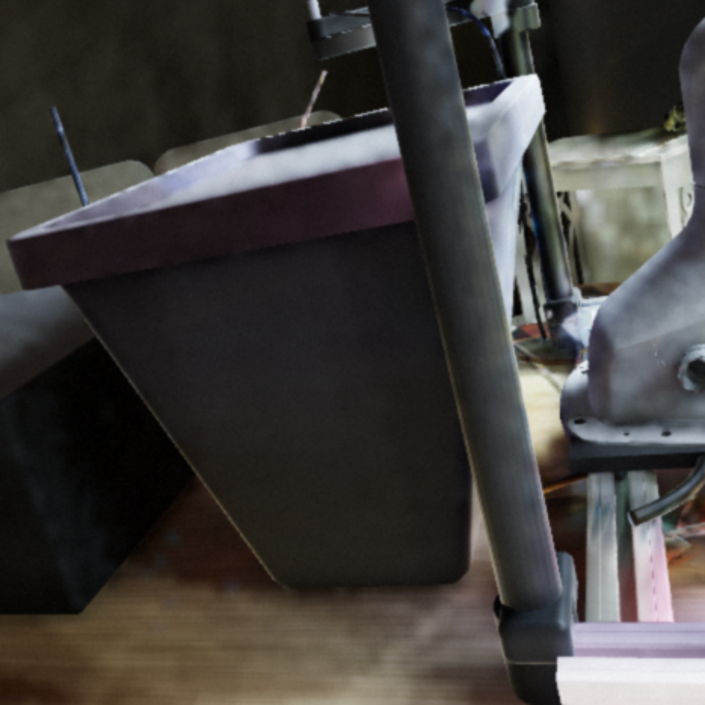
which one is more distant the black rectangular box located at x=47, y=470 or the dark tapered bin located at x=160, y=215
Answer: black rectangular box
checking depth order, point x=242, y=664 or point x=571, y=242 nearer the camera?
Answer: point x=242, y=664
What distance separates point x=515, y=494 from the camera (centimeters)?
Answer: 37.9
